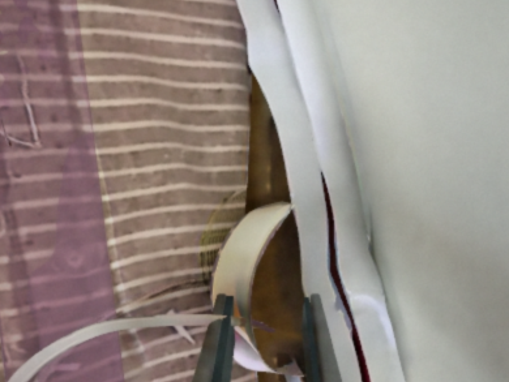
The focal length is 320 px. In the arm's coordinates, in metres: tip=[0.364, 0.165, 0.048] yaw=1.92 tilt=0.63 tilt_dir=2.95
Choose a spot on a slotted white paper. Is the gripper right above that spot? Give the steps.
Slotted white paper: at (299, 103)
Going straight down, the gripper lands at: (245, 291)
Error right in the picture ≈ 0.018 m
Error up in the picture ≈ 0.094 m
Picture right, in the arm's axes = (cos(yaw), sin(yaw)) = (cos(1.92), sin(1.92)) = (-0.342, 0.940)
Picture up, in the arm's axes = (-sin(yaw), cos(yaw)) = (-0.940, -0.342)
Move = error right * picture right + error up * picture up = 0.018 * (-0.342, 0.940) + 0.094 * (-0.940, -0.342) = (-0.095, -0.015) m
Target = tip + move = (0.364, 0.165) + (-0.095, -0.015) = (0.269, 0.150) m
Length of the move = sqrt((-0.095)^2 + (-0.015)^2) = 0.096 m
Lined up (within 0.02 m)? 0.096 >= 0.02, so no
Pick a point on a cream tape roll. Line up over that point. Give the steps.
Cream tape roll: at (242, 237)
Going straight down, the gripper lands at: (245, 291)
Error right in the picture ≈ -0.009 m
Error up in the picture ≈ 0.032 m
Picture right, in the arm's axes = (cos(yaw), sin(yaw)) = (cos(1.92), sin(1.92)) = (-0.342, 0.940)
Picture up, in the arm's axes = (-sin(yaw), cos(yaw)) = (-0.940, -0.342)
Move = error right * picture right + error up * picture up = -0.009 * (-0.342, 0.940) + 0.032 * (-0.940, -0.342) = (-0.027, -0.019) m
Target = tip + move = (0.364, 0.165) + (-0.027, -0.019) = (0.337, 0.146) m
Length of the move = sqrt((-0.027)^2 + (-0.019)^2) = 0.033 m
Lined up before the move (within 0.02 m)? 0.033 >= 0.02, so no
